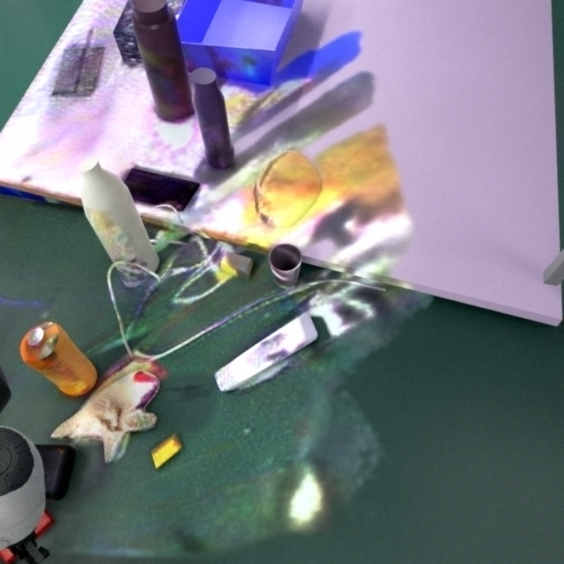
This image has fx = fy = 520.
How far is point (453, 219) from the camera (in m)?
0.999
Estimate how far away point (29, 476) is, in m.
0.527
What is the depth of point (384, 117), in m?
1.129
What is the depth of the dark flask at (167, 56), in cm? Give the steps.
Actual size ≈ 8.1 cm
Edges: (143, 62), (184, 53)
Size in pixels = √((184 - 143)² + (62 - 53)²) = 42 px
Depth = focal length · actual size / size in pixels = 520 · 8.1 / 42 = 100.3 cm
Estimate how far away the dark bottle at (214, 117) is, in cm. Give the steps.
Actual size ≈ 5.6 cm
Edges: (197, 121), (226, 115)
Size in pixels = √((226 - 197)² + (121 - 115)²) = 30 px
Depth = focal length · actual size / size in pixels = 520 · 5.6 / 30 = 97.1 cm
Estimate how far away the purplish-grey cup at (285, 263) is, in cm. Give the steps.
Actual size ≈ 8.5 cm
Edges: (285, 243), (285, 287)
Size in pixels = 287 - 243 = 44 px
Depth = focal length · actual size / size in pixels = 520 · 8.5 / 44 = 100.5 cm
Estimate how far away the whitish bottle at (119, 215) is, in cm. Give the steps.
Actual size ≈ 7.8 cm
Edges: (93, 227), (136, 208)
Size in pixels = √((136 - 93)² + (227 - 208)²) = 47 px
Depth = focal length · actual size / size in pixels = 520 · 7.8 / 47 = 86.3 cm
